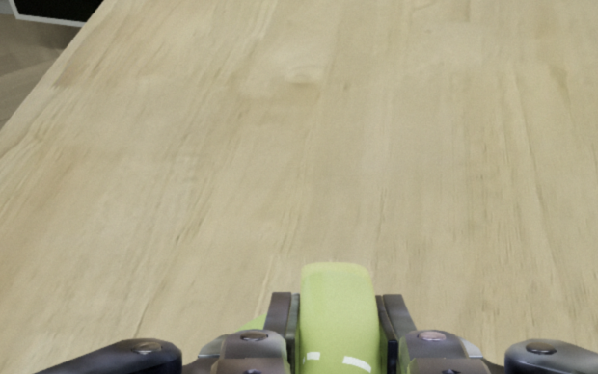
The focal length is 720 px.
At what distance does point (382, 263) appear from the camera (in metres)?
0.345

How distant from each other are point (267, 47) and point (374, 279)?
0.224 m

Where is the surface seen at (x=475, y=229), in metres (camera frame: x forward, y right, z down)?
(0.359, 0.088, 0.021)

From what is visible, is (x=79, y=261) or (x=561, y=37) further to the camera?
(x=561, y=37)

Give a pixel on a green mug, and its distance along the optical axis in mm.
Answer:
(347, 303), 156 mm

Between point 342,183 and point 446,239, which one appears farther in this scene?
point 342,183

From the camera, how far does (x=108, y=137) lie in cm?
43.7

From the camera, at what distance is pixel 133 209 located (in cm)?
38.6

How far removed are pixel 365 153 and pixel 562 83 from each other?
0.141m

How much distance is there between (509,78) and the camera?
0.458 m

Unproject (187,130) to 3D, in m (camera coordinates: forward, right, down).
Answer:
(0.437, -0.067, -0.034)

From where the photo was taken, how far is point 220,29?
0.528 meters

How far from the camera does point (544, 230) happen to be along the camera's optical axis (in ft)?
1.165

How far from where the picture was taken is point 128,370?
118 mm

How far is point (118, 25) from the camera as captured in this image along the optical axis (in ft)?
1.778

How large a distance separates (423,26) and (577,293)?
9.92 inches

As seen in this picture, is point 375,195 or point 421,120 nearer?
point 375,195

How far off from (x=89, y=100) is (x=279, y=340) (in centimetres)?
37.1
